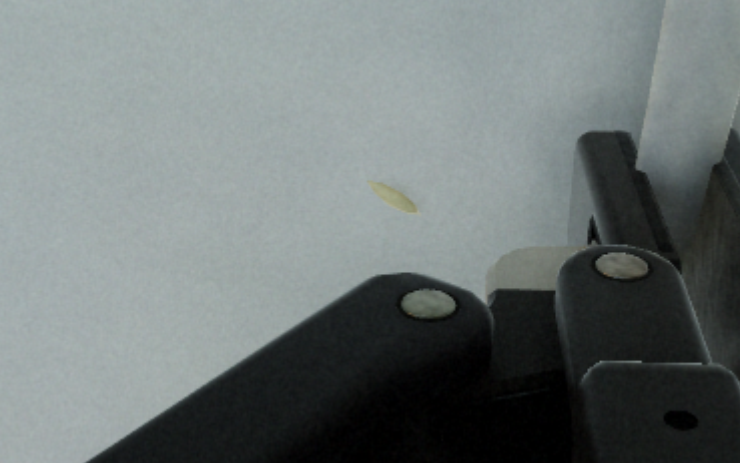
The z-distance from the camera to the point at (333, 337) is eleven centimetres.
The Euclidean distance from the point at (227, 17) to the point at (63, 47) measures two centimetres.
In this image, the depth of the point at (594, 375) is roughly ten centimetres.
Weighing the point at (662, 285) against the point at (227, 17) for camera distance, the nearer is the point at (662, 285).
